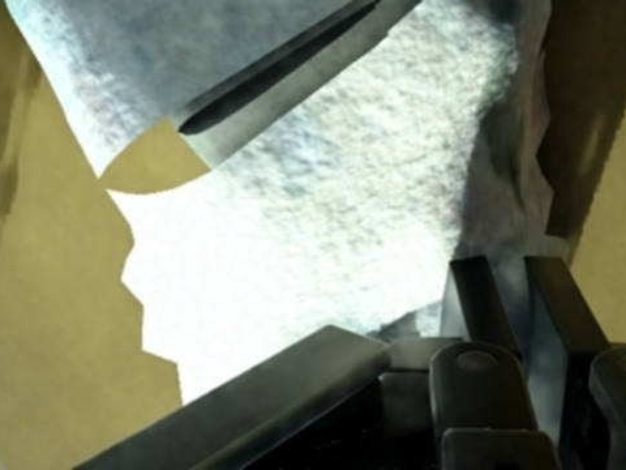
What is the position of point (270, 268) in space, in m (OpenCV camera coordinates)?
(-0.006, 0.005, 0.149)

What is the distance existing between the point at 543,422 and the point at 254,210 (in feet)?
0.178

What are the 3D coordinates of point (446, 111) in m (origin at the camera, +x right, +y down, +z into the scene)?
(0.020, -0.019, 0.149)

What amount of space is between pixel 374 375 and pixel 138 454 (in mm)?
33

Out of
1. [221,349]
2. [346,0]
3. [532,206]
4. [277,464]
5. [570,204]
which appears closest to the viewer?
[277,464]

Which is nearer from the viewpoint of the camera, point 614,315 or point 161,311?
point 161,311

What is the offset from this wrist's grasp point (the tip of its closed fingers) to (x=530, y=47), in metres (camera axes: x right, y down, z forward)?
(0.003, -0.044, -0.009)

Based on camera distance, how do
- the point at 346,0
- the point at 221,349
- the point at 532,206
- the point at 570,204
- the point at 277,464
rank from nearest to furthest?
1. the point at 277,464
2. the point at 346,0
3. the point at 221,349
4. the point at 532,206
5. the point at 570,204

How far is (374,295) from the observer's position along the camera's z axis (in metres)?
0.165

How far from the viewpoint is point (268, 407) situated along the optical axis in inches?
4.28

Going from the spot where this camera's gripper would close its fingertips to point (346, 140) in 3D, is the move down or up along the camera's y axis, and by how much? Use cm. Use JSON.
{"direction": "up", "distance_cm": 2.6}

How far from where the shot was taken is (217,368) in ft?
0.538

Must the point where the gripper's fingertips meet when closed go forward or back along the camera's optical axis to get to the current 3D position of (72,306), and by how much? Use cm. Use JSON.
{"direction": "forward", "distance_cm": 4.9}

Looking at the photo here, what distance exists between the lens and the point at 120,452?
0.329ft

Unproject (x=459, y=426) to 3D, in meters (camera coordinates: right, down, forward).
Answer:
(0.017, 0.022, 0.112)

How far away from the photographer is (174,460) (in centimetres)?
9.9

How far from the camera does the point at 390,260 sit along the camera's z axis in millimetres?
161

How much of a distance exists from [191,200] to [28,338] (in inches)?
3.87

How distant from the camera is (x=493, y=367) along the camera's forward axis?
0.411 feet

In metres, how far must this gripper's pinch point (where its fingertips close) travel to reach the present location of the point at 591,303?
0.056

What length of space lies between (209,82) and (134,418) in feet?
0.386

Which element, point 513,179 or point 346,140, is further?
point 513,179

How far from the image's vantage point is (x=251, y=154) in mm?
140

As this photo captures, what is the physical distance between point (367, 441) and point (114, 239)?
0.111m

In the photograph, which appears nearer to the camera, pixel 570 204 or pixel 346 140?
pixel 346 140

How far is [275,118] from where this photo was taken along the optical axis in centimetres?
14.9
